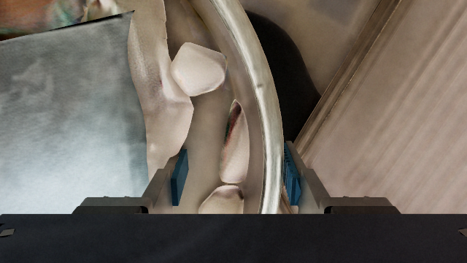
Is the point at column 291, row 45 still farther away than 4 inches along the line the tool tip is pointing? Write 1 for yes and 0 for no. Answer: 1
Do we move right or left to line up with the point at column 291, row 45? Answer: Right.
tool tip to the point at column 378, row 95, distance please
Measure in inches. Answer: 6.0 inches.
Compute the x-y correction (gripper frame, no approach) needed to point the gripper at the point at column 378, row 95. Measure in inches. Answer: 4.9 inches to the right, then 0.7 inches up.
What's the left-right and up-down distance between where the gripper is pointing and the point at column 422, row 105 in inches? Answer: 5.3 inches to the right, then 0.9 inches up.
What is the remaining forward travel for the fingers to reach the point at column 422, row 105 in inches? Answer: 1.4 inches.
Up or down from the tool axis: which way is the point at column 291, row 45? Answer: Up.
